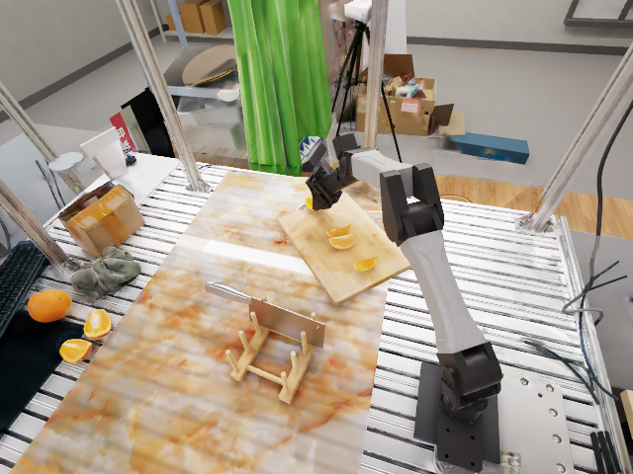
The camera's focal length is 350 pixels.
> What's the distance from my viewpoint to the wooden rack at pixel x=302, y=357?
~731 millimetres
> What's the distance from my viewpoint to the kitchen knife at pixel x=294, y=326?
~738 millimetres
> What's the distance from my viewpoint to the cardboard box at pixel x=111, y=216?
~950 millimetres
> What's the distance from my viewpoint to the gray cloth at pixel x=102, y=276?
~873 millimetres
